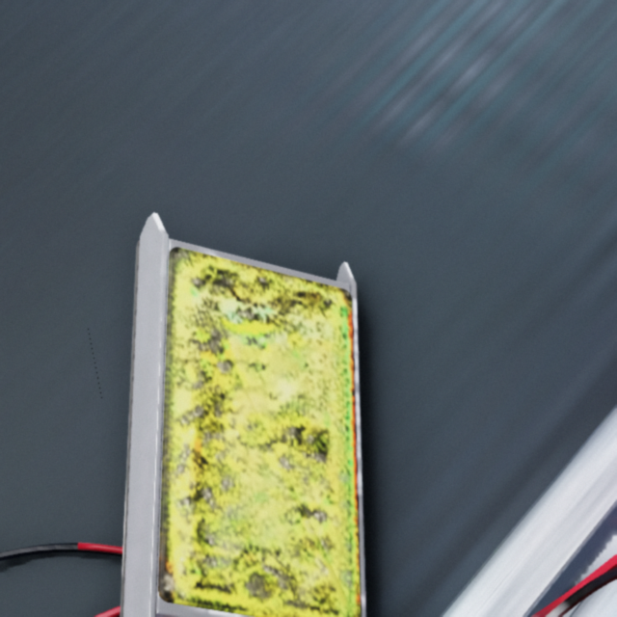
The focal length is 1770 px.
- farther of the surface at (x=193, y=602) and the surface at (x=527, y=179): surface at (x=527, y=179)
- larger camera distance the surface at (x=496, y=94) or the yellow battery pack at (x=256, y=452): surface at (x=496, y=94)
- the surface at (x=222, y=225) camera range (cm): 49
